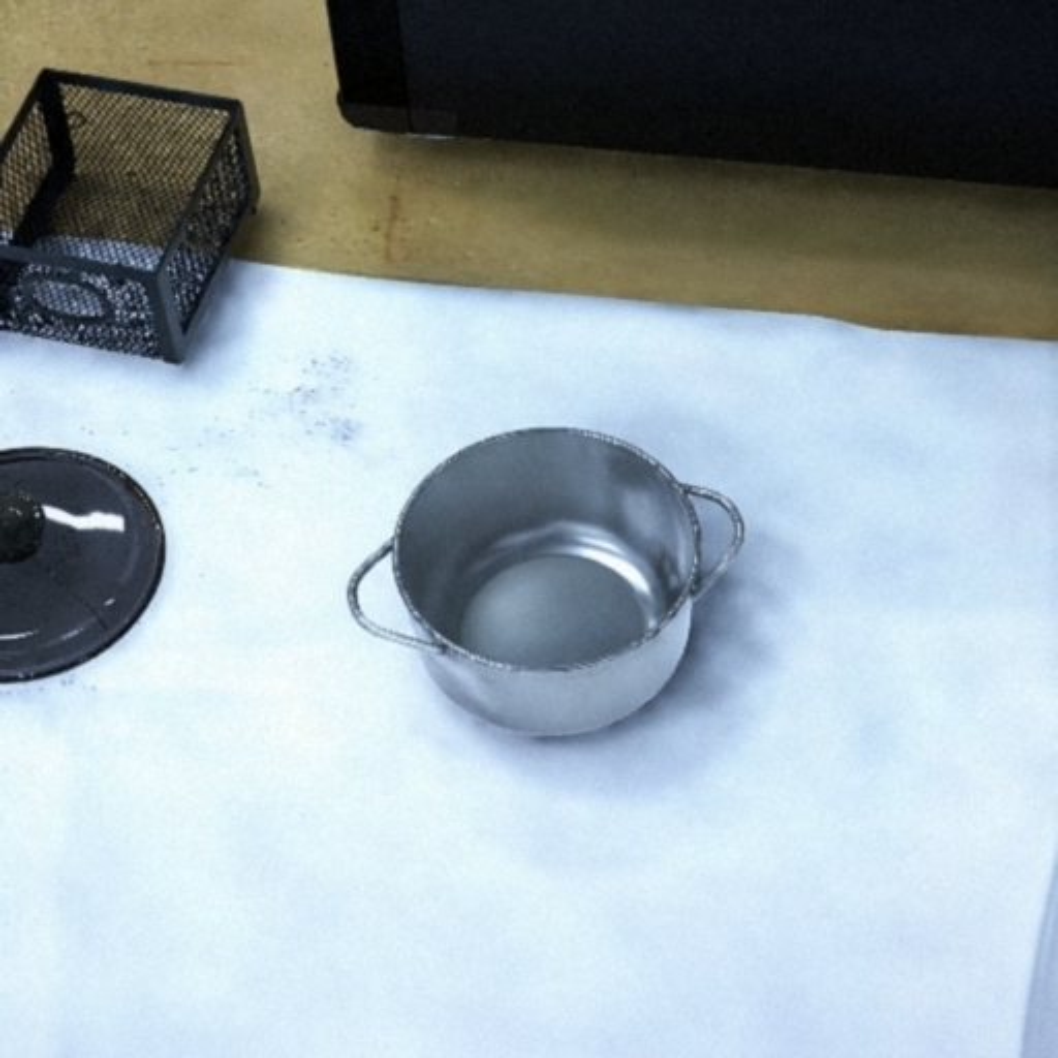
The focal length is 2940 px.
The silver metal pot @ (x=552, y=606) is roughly 0.4 ft across.
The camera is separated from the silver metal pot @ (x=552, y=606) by 4.0 ft.
